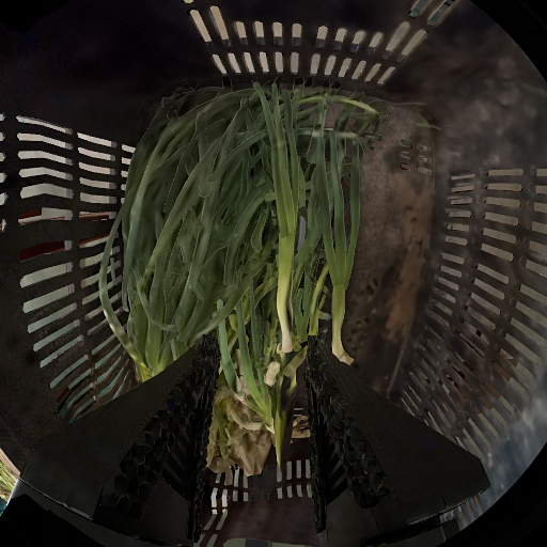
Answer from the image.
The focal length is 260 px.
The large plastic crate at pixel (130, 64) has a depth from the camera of 15.8 cm.
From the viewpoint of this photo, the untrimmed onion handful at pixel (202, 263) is 23.6 cm away.
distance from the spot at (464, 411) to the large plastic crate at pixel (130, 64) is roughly 48.7 cm
